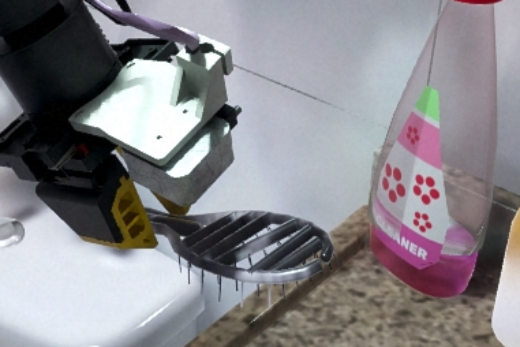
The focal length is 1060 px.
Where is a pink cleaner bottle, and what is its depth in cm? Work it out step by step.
Location: (426, 165)
Opposite edges: (386, 135), (496, 157)
Size in the image = sqrt((496 - 386)^2 + (157 - 135)^2) = 112 px
True size: about 6.9 cm
Distance from the camera = focal length * true size / size in the image = 1060 * 6.9 / 112 = 65.3 cm
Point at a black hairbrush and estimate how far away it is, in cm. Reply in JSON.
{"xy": [204, 253], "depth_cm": 55.3}
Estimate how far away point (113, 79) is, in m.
0.549
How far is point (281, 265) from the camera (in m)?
0.524
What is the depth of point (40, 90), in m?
0.534
